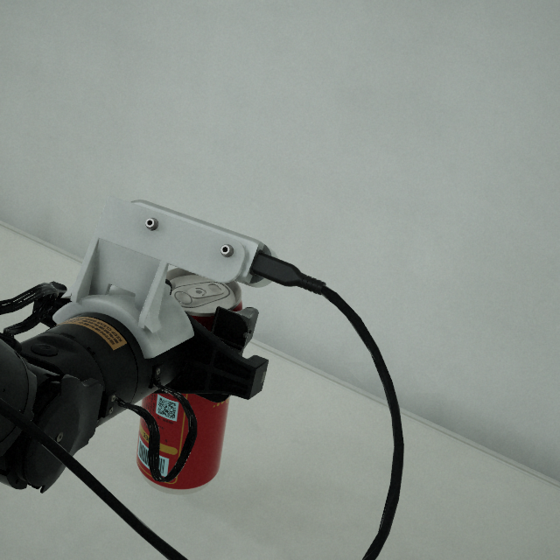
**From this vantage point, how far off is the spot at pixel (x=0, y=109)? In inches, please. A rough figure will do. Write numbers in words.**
Forty-five inches

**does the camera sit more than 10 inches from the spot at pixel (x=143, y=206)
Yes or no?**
Yes

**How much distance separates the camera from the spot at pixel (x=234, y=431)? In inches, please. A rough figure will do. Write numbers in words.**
Forty inches

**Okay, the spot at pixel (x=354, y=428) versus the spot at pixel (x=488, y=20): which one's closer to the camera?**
The spot at pixel (x=488, y=20)

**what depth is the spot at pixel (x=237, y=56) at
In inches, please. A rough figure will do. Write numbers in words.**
Thirty-nine inches

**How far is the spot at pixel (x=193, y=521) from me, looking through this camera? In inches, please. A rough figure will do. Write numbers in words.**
Thirty-six inches

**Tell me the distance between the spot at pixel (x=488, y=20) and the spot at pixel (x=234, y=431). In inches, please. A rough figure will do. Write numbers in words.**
Fourteen inches

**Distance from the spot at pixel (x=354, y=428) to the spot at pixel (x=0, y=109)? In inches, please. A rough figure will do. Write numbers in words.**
Sixteen inches

